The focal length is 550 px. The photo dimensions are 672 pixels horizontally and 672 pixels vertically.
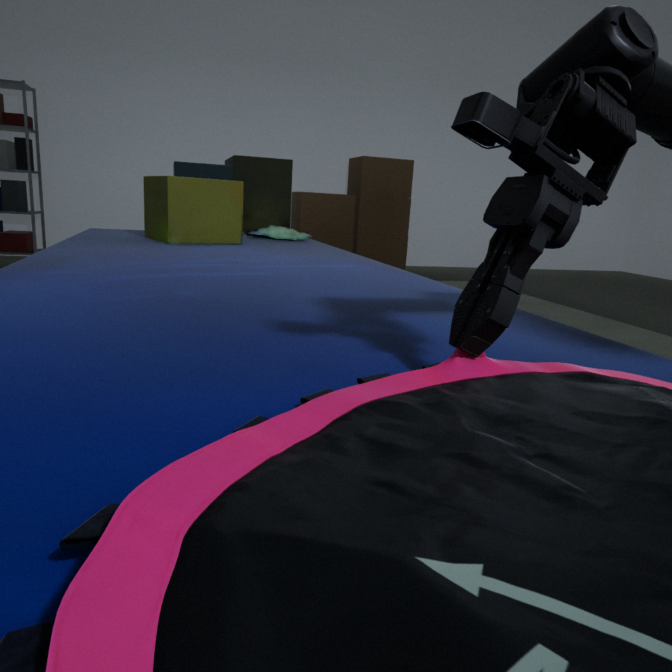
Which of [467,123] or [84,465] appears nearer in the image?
[84,465]

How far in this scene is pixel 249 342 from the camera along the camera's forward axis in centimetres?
71.8

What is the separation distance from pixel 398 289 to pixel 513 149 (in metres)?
0.70

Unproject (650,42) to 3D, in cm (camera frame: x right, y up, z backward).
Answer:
(31.7, 29.6, -55.4)

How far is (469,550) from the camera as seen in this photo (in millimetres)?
288

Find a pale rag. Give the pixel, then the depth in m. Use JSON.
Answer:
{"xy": [287, 231], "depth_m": 2.437}

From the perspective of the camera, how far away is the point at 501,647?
0.22m

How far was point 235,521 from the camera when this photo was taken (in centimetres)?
28.1

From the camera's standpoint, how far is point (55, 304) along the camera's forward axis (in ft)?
2.87

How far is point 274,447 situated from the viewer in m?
0.39

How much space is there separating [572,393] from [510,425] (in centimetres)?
10.3

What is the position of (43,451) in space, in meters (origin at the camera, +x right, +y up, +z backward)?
(-0.208, -0.083, -0.391)

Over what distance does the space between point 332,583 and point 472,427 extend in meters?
0.24

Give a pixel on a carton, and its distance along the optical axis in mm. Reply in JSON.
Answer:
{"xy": [170, 223], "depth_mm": 1976}

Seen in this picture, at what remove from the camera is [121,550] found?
0.25 meters

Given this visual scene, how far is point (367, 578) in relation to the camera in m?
0.26

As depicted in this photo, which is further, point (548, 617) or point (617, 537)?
point (617, 537)

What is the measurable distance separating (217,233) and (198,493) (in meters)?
1.89

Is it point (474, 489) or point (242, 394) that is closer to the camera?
point (474, 489)
